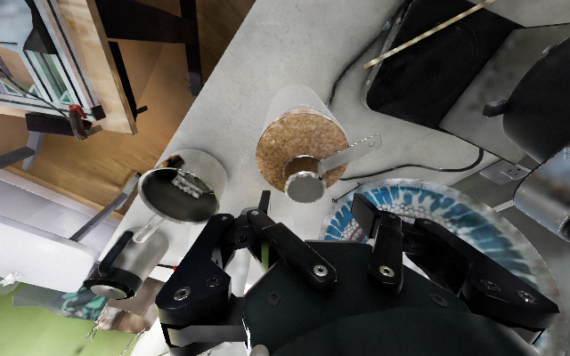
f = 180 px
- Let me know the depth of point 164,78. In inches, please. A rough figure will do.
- It's about 45 inches away.
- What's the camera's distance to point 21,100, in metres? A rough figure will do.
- Estimated at 0.50 metres.
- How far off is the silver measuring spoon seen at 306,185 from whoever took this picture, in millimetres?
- Somewhere near 192 millimetres.
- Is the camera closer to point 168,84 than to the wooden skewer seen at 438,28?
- No
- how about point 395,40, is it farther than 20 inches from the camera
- No
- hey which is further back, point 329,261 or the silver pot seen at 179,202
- the silver pot seen at 179,202
